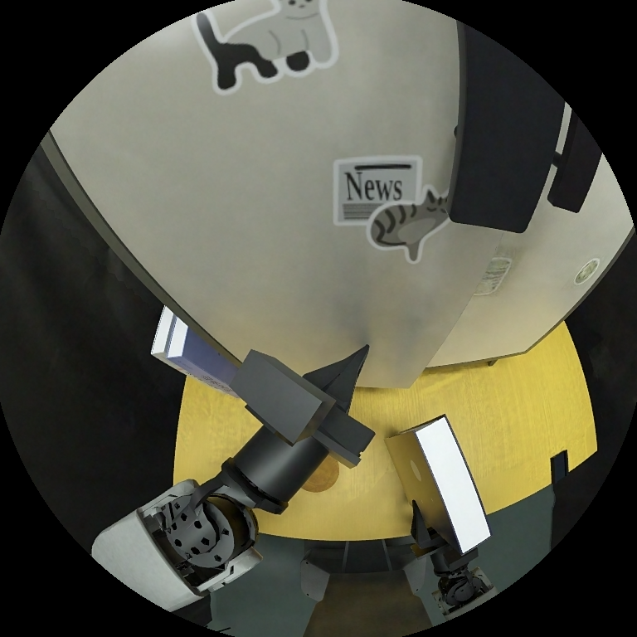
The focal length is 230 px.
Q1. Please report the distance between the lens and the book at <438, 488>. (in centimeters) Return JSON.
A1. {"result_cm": 14.9}

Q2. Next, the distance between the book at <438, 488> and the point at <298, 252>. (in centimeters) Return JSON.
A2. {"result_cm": 23.3}

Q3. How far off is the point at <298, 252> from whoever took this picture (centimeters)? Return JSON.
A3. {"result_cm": 12.5}

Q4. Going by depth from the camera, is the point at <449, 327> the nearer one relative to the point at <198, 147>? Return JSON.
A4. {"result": false}

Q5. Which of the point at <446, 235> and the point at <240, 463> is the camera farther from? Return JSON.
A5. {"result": "point at <240, 463>"}

